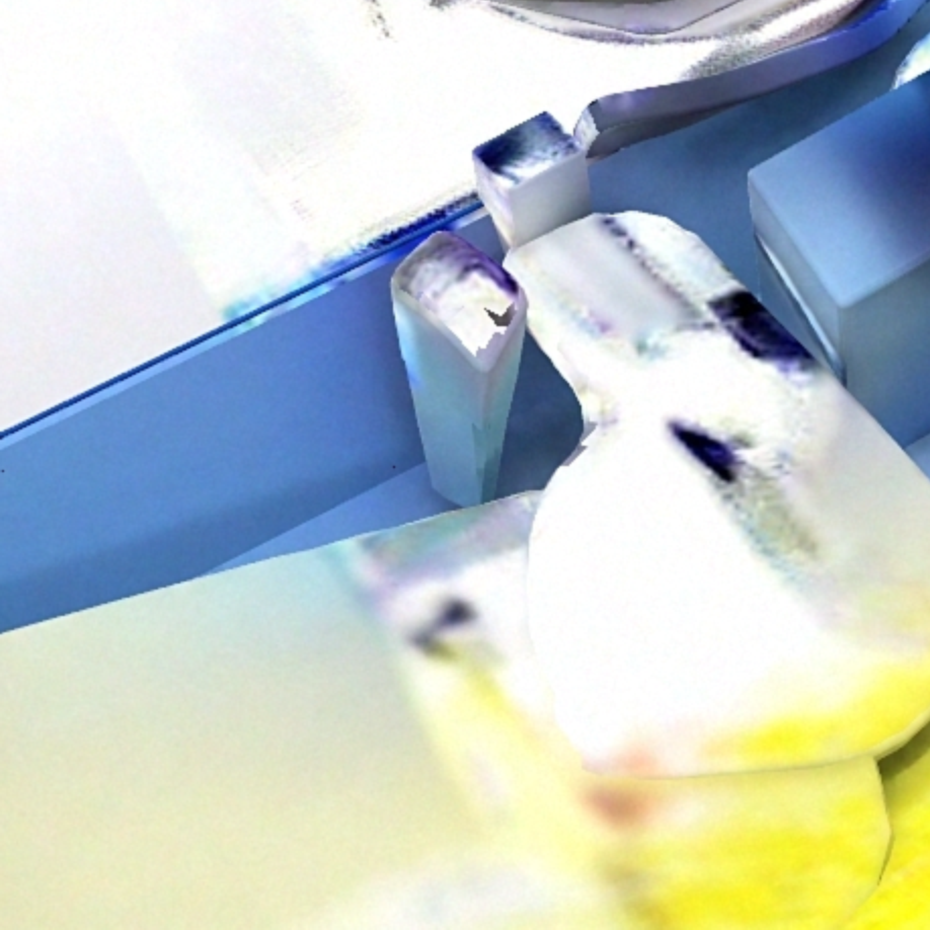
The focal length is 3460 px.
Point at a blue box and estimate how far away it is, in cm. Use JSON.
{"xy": [894, 266], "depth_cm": 121.9}
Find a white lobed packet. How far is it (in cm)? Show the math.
Pixel: (754, 471)
Opposite edges: (537, 503), (927, 476)
Size in pixels = sqrt((927 - 537)**2 + (503 - 476)**2) = 391 px
True size ~ 13.6 cm
Depth = focal length * true size / size in pixels = 3460 * 13.6 / 391 = 120.3 cm
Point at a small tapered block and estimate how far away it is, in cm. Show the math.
Pixel: (465, 347)
Opposite edges: (409, 377), (520, 357)
Size in pixels = sqrt((520 - 409)**2 + (377 - 357)**2) = 113 px
True size ~ 4.3 cm
Depth = focal length * true size / size in pixels = 3460 * 4.3 / 113 = 131.7 cm
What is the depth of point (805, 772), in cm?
113.6
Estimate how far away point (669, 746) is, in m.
1.138
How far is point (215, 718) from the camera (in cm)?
114.6
